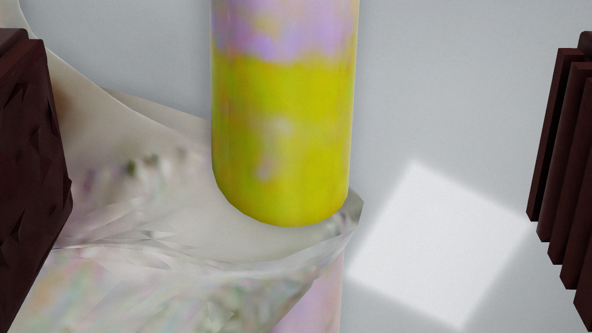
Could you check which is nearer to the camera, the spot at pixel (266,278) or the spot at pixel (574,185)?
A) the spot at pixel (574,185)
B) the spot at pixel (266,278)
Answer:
A
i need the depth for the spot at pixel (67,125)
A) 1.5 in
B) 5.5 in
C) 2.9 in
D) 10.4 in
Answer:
B
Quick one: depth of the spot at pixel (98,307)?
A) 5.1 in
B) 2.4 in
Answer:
A
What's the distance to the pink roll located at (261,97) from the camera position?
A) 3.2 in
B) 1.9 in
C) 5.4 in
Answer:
C
